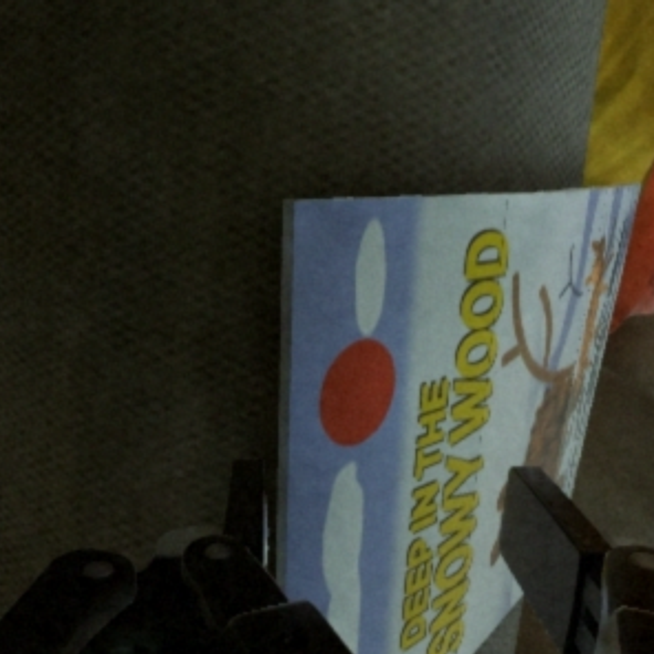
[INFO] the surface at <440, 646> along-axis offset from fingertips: 4.1 centimetres.
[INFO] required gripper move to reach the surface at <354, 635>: 0.2 centimetres left, 4.7 centimetres down, 1.3 centimetres forward.
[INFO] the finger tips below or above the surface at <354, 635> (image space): Above.
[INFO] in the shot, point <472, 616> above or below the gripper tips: Below.
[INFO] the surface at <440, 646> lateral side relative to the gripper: Right.
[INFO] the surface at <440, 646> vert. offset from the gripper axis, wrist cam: 7.1 centimetres down.
